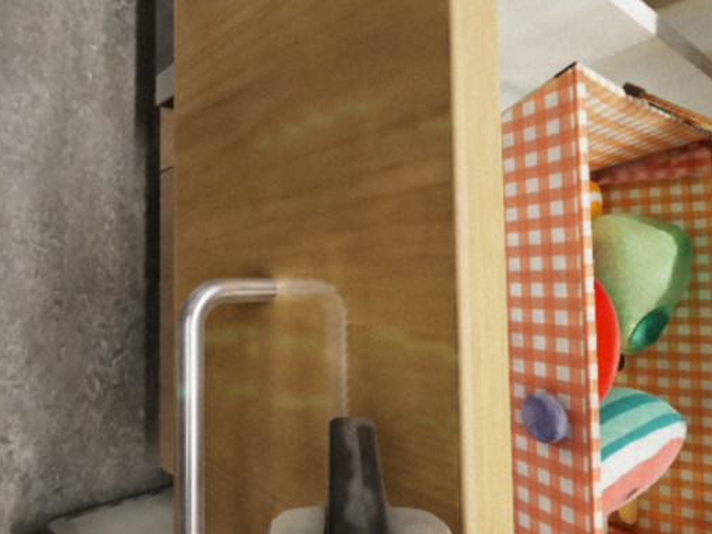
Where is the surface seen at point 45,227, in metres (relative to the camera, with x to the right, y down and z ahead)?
(-0.484, -0.062, 0.800)

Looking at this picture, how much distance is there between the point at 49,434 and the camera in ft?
2.619

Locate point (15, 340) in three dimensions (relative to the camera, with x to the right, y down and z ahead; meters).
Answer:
(-0.509, 0.109, 0.770)

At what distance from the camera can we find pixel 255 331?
0.180 m

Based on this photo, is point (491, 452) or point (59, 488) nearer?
point (491, 452)

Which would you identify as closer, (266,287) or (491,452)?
(491,452)

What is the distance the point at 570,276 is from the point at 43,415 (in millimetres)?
841

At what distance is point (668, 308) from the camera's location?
29.7 cm

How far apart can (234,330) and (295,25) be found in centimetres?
10.5

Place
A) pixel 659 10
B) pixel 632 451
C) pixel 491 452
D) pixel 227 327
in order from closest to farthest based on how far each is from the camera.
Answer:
pixel 491 452, pixel 227 327, pixel 632 451, pixel 659 10

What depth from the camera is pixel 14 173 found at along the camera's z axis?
774 mm

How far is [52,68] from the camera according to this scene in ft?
2.664

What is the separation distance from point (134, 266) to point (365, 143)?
33.25 inches

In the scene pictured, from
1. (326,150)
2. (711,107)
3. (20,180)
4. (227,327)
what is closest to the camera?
(326,150)

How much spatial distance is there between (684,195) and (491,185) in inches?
10.46

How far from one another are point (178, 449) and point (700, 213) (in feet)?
1.063

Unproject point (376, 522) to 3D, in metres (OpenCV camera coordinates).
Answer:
(0.004, 0.048, 0.101)

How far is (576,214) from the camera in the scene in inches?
8.04

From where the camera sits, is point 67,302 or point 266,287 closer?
point 266,287

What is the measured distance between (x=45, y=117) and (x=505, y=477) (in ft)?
2.955

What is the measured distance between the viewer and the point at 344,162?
0.148 m

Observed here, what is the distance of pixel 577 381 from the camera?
0.673 feet

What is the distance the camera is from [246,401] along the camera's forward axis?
183 millimetres
